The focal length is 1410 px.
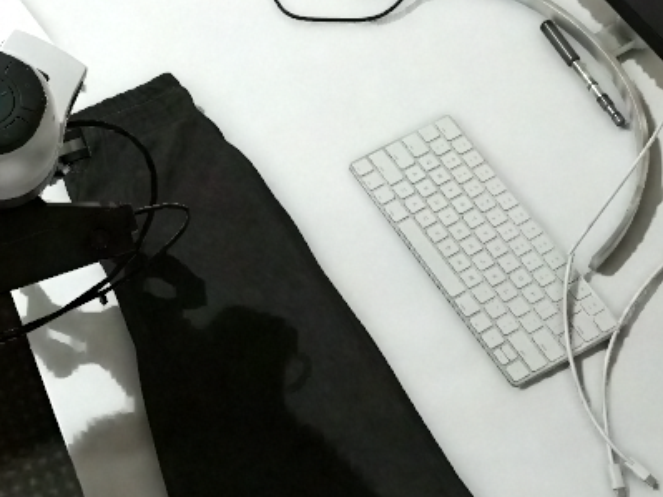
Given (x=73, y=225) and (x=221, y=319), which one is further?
(x=221, y=319)

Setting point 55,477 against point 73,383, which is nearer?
point 73,383

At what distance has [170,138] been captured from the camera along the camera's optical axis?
1.341m

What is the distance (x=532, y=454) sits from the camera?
1194mm

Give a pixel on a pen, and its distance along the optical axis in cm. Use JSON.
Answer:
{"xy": [562, 49], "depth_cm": 141.8}

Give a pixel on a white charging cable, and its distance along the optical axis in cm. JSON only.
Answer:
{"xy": [628, 466], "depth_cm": 118.2}

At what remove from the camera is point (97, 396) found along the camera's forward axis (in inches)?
47.99

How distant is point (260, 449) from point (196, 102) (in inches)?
15.29

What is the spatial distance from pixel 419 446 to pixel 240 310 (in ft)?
0.661

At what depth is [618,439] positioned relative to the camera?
1.202m

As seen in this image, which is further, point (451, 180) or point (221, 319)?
point (451, 180)

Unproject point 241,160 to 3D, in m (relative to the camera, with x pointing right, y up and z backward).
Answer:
(-0.085, 0.083, -1.331)

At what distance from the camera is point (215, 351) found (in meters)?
1.223

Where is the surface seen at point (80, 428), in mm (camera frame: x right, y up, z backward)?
(-215, -154, -1202)

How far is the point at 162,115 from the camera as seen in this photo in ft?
4.467

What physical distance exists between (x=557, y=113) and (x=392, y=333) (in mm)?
298

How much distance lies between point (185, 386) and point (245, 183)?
0.703ft

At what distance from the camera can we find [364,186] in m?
1.336

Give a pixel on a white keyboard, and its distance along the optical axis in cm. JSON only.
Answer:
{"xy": [527, 281], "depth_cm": 127.5}

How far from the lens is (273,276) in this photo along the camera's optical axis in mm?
1264
